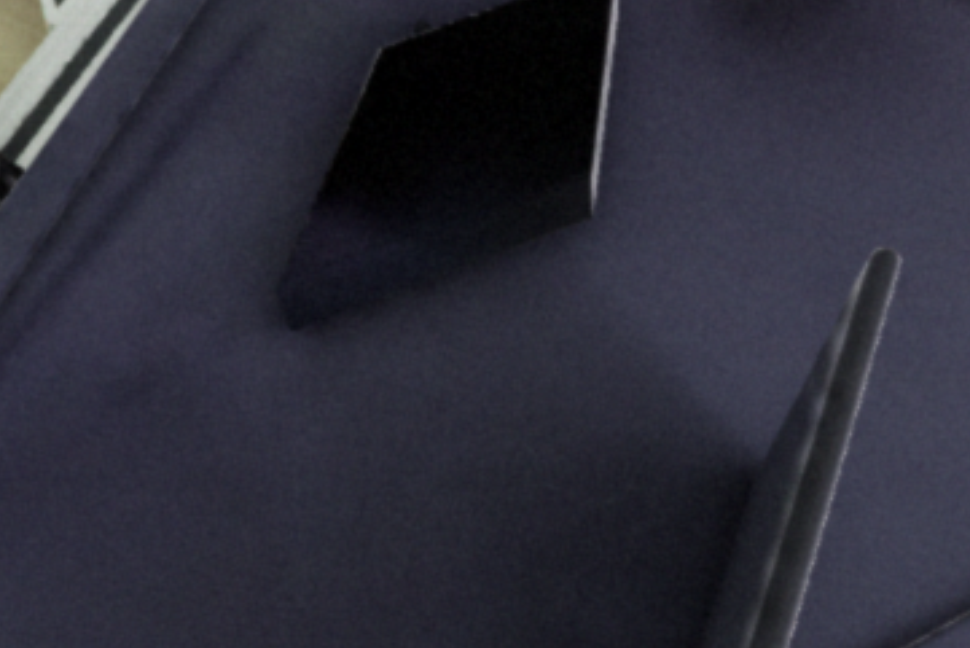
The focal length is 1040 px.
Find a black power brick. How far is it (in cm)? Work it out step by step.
Position in the image: (447, 192)
Edges: (412, 38), (494, 255)
Apparent size = sqrt((494 - 412)^2 + (255 - 38)^2) = 232 px
True size: about 7.5 cm
Distance from the camera = focal length * true size / apparent size = 1040 * 7.5 / 232 = 33.6 cm
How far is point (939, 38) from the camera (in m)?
0.394
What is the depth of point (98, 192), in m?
0.322
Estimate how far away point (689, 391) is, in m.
0.320
